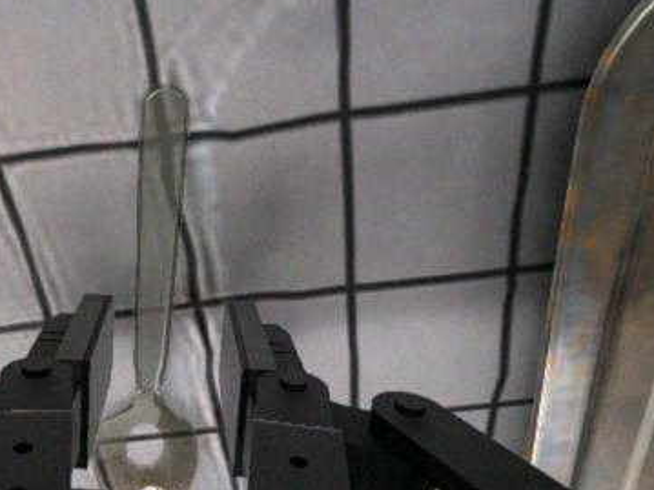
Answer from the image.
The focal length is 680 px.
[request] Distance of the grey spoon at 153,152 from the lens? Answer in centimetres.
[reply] approximately 13.9 cm
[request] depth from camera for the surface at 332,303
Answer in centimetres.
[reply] approximately 17.5 cm
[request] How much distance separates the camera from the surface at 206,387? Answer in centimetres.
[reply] approximately 18.5 cm
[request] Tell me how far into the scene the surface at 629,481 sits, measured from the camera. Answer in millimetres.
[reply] approximately 233 mm
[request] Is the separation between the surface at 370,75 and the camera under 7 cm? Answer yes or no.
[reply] no
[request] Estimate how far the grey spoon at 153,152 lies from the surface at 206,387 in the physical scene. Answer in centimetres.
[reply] approximately 7.5 cm
